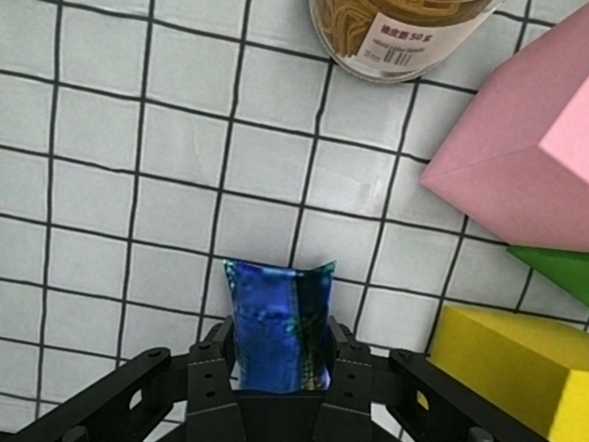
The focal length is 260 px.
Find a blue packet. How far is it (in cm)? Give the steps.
Location: (281, 337)
Opposite edges: (233, 326), (327, 327)
Size in pixels = sqrt((327 - 233)**2 + (327 - 326)**2) = 94 px
True size ~ 4.7 cm
Distance = focal length * true size / size in pixels = 260 * 4.7 / 94 = 13.0 cm
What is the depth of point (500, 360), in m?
0.115
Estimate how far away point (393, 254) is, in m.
0.151
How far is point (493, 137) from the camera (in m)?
0.101
